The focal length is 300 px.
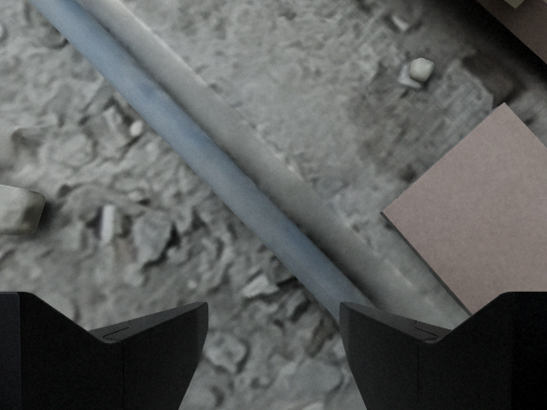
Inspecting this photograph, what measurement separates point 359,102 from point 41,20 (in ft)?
0.630

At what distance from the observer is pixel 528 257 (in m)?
0.157

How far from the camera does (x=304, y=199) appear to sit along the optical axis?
0.162m

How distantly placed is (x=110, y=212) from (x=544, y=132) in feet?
0.848

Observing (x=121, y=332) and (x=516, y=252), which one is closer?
(x=121, y=332)

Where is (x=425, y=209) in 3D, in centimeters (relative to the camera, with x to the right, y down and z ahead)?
(8.2, 0.3, 15.8)

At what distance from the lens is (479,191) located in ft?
0.527

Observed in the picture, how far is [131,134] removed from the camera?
0.169 metres

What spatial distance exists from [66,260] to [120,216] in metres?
0.038

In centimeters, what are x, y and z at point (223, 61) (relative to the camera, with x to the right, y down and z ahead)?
(-2.8, -8.3, 17.1)

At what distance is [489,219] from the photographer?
0.159 meters

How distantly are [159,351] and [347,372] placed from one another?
0.131m

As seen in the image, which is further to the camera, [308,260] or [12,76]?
[12,76]

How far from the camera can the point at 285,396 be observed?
0.161m

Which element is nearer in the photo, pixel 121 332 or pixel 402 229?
pixel 121 332

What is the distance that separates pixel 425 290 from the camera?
0.527ft

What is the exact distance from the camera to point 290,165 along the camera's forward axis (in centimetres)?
16.3
